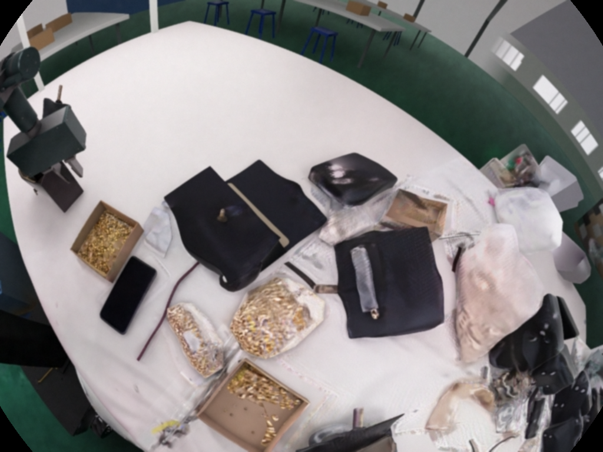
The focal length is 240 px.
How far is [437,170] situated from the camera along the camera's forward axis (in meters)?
0.845

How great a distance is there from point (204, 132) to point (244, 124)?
0.131 metres

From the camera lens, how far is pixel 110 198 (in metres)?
0.498

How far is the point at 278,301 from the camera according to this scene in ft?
1.524

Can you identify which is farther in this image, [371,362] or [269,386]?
[371,362]

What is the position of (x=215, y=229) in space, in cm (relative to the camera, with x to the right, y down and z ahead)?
(-16.6, 0.6, 44.5)

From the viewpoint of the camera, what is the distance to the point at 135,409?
29.9cm

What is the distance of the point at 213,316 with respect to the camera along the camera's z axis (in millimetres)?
439

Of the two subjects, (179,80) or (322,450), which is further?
(179,80)

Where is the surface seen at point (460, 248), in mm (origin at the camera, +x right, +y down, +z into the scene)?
(518, 72, 672)

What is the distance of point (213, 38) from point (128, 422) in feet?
5.667

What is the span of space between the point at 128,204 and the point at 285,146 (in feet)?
1.563

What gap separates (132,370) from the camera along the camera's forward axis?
339 mm

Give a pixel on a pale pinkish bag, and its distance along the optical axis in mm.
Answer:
(496, 274), 505 mm

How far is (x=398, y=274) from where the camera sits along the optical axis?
523 millimetres

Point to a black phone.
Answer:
(132, 297)

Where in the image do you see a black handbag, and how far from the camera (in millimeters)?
(230,219), 458 millimeters

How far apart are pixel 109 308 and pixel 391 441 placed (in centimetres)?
66.5

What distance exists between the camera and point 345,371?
0.438 m

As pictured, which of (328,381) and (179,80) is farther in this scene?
(179,80)
